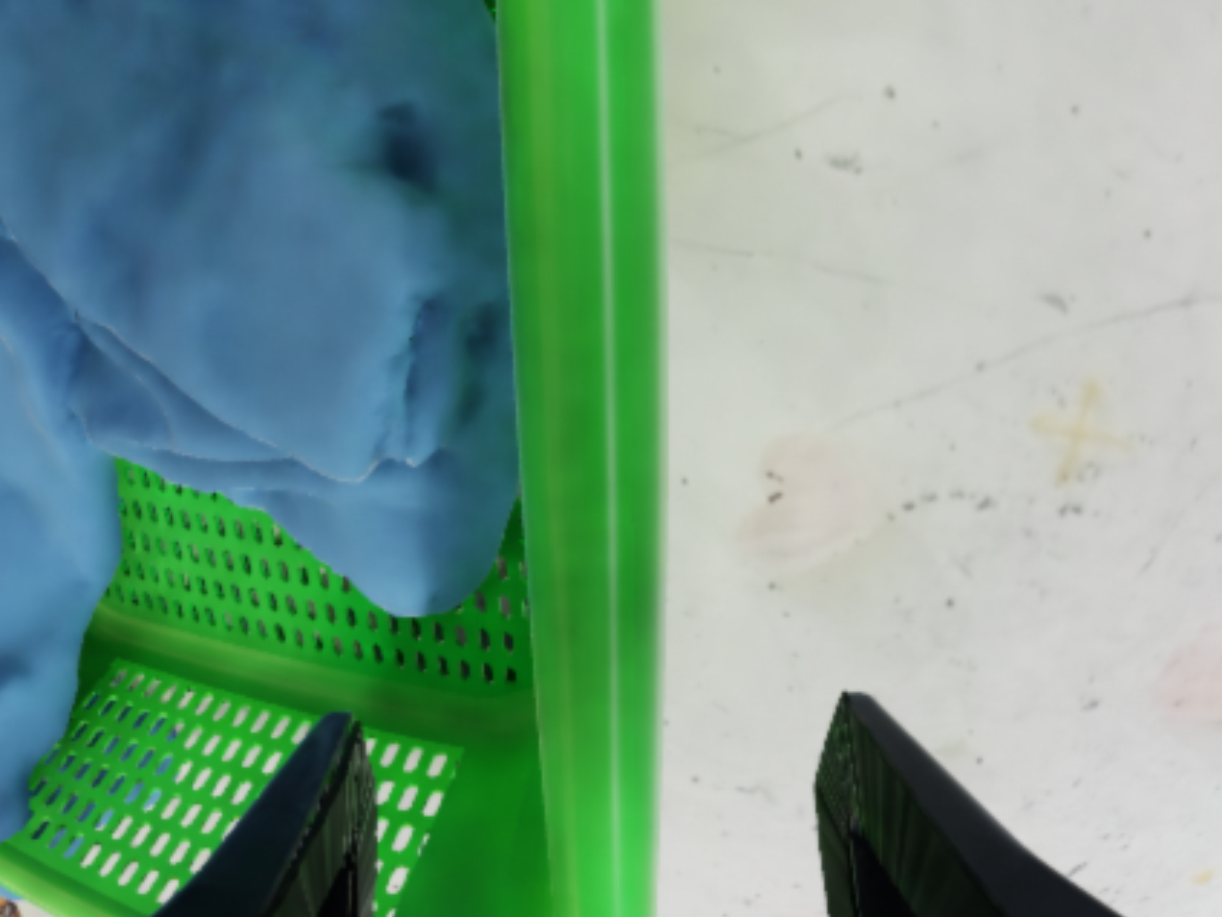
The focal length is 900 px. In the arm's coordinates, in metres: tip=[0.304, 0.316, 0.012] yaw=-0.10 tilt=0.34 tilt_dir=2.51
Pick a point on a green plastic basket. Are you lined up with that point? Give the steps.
Green plastic basket: pixel (534, 811)
Going straight down, the gripper lands at: (621, 687)
Error right in the picture ≈ -0.034 m
Error up in the picture ≈ -0.098 m
Picture right, in the arm's axes = (cos(yaw), sin(yaw)) = (cos(-0.10), sin(-0.10)) = (0.995, -0.100)
Picture up, in the arm's axes = (-sin(yaw), cos(yaw)) = (0.100, 0.995)
Move = error right · picture right + error up · picture up = -0.034 · (0.995, -0.100) + (-0.098) · (0.100, 0.995) = (-0.044, -0.094) m
New position = tip + move = (0.304, 0.316) + (-0.044, -0.094) = (0.260, 0.222) m
Distance to move = √((-0.044)² + (-0.094)²) = 0.104 m
Lined up (within 0.02 m)? 0.104 ≥ 0.02, so no
